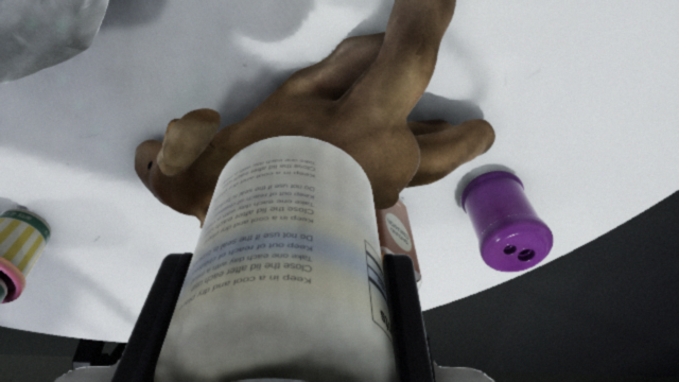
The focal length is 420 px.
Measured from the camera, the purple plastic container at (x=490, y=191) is 287 millimeters away.
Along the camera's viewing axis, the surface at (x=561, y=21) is 237 millimeters out.
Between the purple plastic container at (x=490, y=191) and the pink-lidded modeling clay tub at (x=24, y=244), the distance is 332 millimeters.
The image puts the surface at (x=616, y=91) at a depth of 264 millimeters.
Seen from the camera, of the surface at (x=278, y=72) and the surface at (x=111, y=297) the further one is the surface at (x=111, y=297).
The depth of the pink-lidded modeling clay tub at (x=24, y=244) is 298 millimeters.
